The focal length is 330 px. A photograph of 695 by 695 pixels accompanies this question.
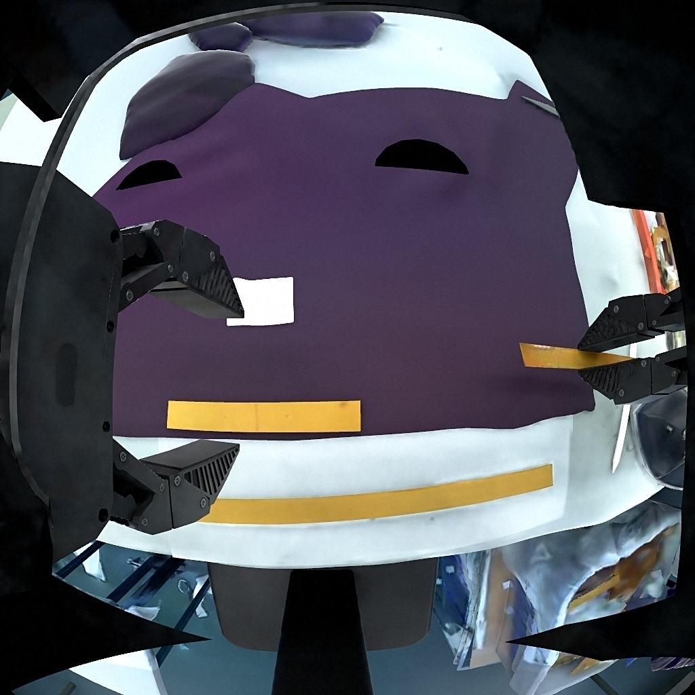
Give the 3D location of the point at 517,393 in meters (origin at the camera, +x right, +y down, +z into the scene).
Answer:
(0.158, 0.043, 0.279)

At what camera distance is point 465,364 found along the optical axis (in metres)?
0.278

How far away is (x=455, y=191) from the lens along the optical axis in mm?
289

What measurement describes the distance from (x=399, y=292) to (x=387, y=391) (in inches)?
3.33

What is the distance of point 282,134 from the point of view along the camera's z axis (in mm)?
278

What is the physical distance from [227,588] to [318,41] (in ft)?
3.561

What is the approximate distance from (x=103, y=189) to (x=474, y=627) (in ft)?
3.784

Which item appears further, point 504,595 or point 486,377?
point 504,595

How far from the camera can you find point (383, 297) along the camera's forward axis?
0.916 ft

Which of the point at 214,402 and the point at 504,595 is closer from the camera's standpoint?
the point at 214,402

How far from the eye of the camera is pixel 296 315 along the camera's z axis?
10.75 inches

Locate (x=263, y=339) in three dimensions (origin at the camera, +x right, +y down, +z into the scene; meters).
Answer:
(-0.070, -0.007, 0.269)

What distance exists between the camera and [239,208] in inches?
10.98

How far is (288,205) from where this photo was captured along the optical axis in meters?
0.281

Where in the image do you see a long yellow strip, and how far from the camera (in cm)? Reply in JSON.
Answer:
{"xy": [356, 511], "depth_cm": 26.0}

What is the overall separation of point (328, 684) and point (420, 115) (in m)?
0.748

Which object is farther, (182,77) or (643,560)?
(643,560)

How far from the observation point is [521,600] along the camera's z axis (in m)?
0.546
